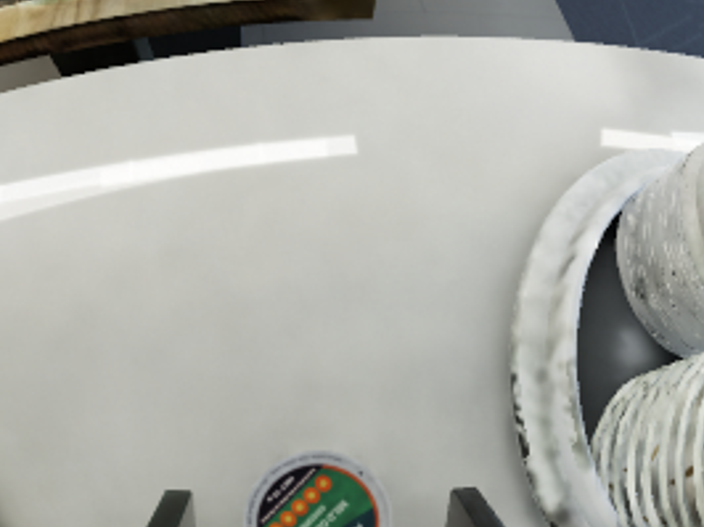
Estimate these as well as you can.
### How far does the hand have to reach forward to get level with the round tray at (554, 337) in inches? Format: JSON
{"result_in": 2.7}

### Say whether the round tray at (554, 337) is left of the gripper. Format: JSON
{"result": false}

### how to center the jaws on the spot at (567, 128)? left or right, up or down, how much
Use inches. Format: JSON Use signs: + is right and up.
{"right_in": 5.6, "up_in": 5.3}

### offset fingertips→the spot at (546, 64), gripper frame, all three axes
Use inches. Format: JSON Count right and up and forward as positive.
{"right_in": 5.5, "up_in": 7.0, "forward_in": 5.9}

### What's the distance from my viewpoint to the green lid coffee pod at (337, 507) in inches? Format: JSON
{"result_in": 6.6}

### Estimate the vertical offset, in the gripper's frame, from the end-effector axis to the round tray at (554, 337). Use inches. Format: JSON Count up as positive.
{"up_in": 1.4}

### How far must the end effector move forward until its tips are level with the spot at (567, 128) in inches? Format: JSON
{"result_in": 5.2}

